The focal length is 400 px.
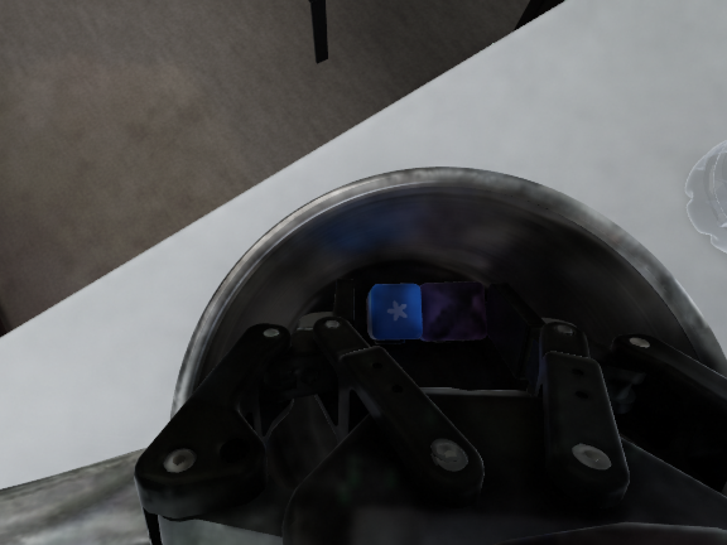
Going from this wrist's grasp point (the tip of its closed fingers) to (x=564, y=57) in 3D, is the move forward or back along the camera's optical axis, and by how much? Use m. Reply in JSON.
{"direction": "forward", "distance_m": 0.053}

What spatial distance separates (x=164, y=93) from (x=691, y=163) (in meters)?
1.133

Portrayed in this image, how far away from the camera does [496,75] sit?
0.730ft

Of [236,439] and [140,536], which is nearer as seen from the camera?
[236,439]

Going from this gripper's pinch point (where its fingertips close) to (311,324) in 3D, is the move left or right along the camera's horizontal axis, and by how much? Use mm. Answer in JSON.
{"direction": "left", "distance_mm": 40}

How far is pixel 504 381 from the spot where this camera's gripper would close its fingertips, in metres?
0.059

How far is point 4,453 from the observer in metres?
0.172

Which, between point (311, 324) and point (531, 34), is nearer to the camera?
point (311, 324)

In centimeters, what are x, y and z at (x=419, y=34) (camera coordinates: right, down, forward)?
(14.6, -64.1, 108.4)

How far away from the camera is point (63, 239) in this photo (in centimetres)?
92.4

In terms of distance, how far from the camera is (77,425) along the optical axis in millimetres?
176

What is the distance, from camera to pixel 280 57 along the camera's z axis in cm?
104.8

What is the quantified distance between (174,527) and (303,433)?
112 millimetres

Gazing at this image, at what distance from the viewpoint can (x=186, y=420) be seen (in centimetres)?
8.1

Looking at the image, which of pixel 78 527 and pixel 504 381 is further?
pixel 504 381

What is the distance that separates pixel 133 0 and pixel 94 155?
0.468 meters

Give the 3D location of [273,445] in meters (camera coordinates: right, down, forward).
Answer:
(-0.041, 0.077, 0.173)

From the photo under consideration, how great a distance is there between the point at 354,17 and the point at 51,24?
83.7cm

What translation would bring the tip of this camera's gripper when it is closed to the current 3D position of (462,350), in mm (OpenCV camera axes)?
(23, 25, 17)

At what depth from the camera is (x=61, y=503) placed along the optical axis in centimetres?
9.6

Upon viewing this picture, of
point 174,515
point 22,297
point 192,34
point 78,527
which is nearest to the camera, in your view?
point 174,515

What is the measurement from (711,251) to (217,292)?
0.236 meters

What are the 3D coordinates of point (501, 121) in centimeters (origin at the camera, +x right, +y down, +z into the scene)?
(7.2, -8.0, 21.8)

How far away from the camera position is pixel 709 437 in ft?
0.344

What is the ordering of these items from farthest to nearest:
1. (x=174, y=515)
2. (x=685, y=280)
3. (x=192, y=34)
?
(x=192, y=34), (x=685, y=280), (x=174, y=515)

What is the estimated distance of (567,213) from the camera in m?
0.123

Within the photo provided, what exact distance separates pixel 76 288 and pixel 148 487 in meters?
1.066
